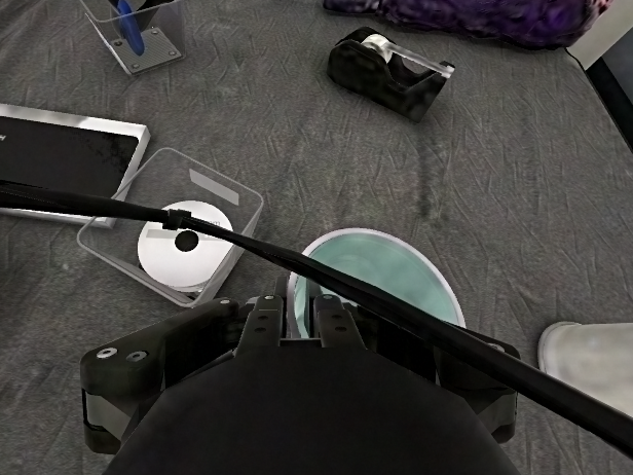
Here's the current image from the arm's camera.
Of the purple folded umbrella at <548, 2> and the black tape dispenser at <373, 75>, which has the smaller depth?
The black tape dispenser, by the look of it.
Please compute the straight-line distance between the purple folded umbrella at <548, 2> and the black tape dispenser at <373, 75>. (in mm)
approx 310 mm
